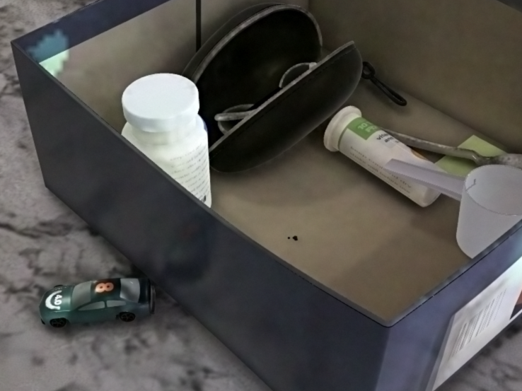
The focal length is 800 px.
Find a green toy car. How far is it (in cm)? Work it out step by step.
Position in the image: (141, 301)
Edge pixels: (38, 307), (155, 296)
Apparent size = sqrt((155 - 38)^2 + (307 - 296)^2) = 118 px
Real size: about 7.1 cm
Depth = focal length * real size / apparent size = 800 * 7.1 / 118 = 48.1 cm
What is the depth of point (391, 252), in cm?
51.8
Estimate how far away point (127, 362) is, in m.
0.47
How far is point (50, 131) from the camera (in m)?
0.51
